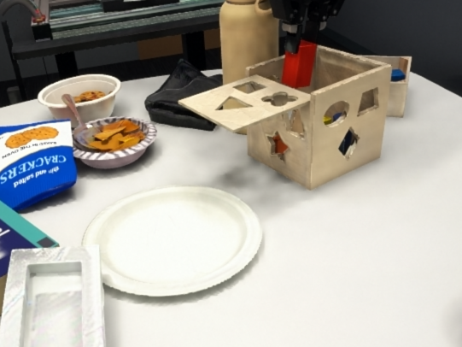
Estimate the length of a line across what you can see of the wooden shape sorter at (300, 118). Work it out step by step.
True size ≈ 19.5 cm
Edges: (273, 58), (330, 181)
Apparent size = √((330 − 273)² + (181 − 58)²) = 136 px
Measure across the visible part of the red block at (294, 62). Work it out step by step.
True size ≈ 3.9 cm
Edges: (284, 61), (313, 66)
Apparent size = √((313 − 284)² + (66 − 61)²) = 29 px
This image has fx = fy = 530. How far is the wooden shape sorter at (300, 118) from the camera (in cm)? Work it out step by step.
Depth = focal length × true size / apparent size = 530 × 19.5 / 136 = 76.0 cm
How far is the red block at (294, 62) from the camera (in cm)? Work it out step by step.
Depth = focal length × true size / apparent size = 530 × 3.9 / 29 = 71.3 cm
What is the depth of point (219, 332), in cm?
52.4
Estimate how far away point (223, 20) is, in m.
0.800
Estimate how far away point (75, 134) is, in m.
0.861
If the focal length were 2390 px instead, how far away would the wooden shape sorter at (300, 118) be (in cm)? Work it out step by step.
Depth = focal length × true size / apparent size = 2390 × 19.5 / 136 = 342.7 cm
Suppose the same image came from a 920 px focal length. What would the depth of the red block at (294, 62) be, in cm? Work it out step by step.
Depth = focal length × true size / apparent size = 920 × 3.9 / 29 = 123.7 cm
